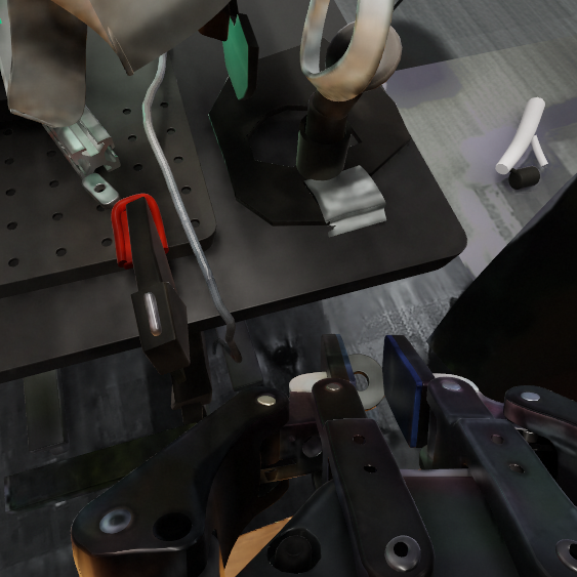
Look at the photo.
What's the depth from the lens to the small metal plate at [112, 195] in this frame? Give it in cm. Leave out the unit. 27.3
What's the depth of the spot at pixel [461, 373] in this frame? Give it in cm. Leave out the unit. 109.1
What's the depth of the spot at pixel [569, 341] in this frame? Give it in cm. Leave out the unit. 75.3
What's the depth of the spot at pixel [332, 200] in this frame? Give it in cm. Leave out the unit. 29.2
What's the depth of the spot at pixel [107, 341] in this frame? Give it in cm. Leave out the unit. 25.1
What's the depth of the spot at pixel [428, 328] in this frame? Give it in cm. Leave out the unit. 118.5
